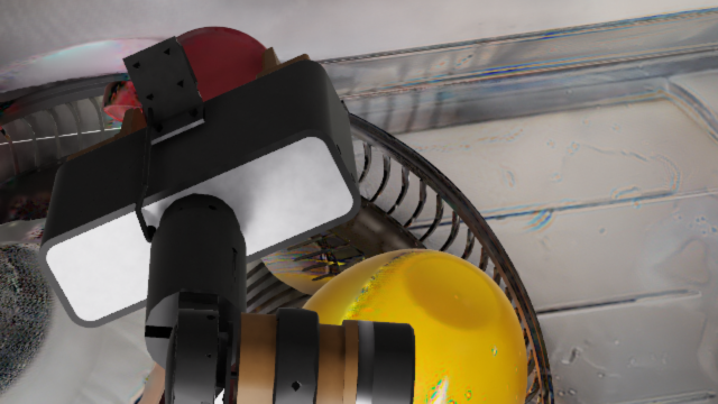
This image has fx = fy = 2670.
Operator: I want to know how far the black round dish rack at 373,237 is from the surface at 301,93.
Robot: 0.48 m
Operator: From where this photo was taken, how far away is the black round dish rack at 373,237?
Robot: 1.68 m
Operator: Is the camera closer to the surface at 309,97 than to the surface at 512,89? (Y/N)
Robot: Y
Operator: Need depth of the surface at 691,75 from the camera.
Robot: 1.74 m
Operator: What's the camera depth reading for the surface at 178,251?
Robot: 1.12 m
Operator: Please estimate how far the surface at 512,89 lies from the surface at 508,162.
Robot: 0.05 m
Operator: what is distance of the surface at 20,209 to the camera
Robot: 1.68 m
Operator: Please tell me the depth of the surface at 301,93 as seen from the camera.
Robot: 1.21 m
